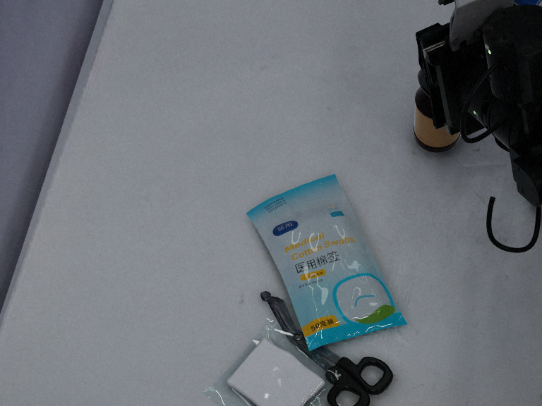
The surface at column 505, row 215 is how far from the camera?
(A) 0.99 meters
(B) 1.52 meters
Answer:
B
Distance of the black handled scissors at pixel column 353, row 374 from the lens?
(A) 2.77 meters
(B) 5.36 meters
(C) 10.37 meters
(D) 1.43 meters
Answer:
D
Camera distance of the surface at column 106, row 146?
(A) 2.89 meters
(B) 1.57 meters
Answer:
B
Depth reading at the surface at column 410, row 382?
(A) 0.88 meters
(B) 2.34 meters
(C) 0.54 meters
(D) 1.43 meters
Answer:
D
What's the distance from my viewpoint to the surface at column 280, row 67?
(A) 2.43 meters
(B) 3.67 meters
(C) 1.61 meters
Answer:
C
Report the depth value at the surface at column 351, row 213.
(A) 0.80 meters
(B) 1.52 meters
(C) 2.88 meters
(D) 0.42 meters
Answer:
B
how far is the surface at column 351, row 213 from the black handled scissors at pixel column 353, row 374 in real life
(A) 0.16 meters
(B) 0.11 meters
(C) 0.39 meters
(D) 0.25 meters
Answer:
A
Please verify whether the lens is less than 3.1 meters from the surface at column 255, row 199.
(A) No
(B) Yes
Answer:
B
